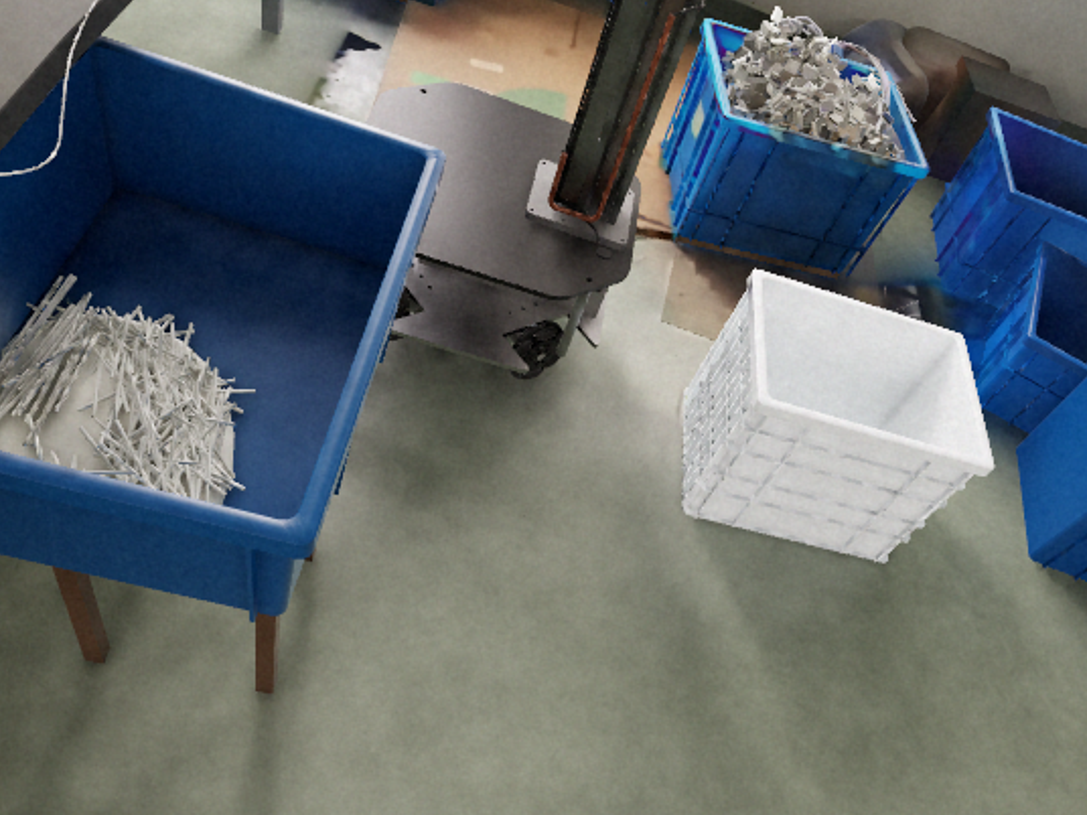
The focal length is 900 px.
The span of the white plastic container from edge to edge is 60 cm.
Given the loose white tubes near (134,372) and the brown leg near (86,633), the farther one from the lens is the brown leg.
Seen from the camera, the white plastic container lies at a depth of 156 cm.
